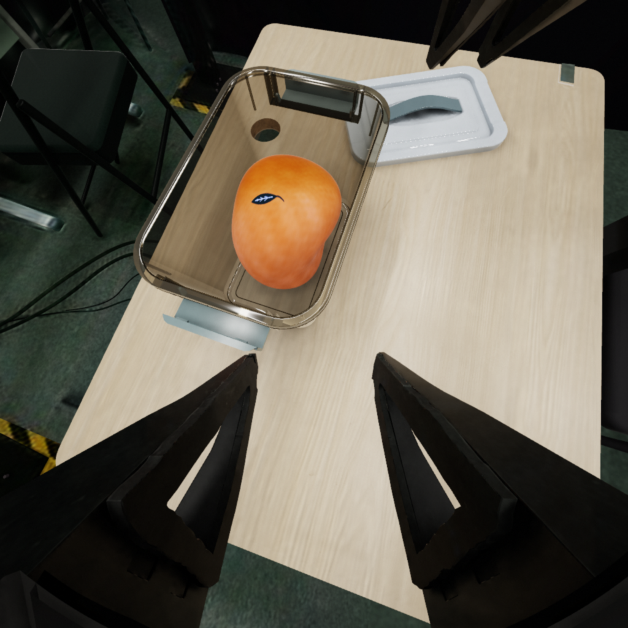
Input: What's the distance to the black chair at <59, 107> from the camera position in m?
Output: Maybe 0.600 m.
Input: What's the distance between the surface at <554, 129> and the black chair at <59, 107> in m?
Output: Best guess: 1.155 m.
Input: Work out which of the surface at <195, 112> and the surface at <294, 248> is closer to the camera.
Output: The surface at <294, 248> is nearer.
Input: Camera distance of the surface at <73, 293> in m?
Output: It's 0.953 m away.
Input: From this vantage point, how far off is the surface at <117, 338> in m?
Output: Looks like 0.287 m.
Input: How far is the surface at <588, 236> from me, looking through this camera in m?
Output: The camera is 0.291 m from the surface at <588, 236>.
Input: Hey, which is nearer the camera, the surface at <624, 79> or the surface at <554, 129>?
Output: Looks like the surface at <554, 129>.
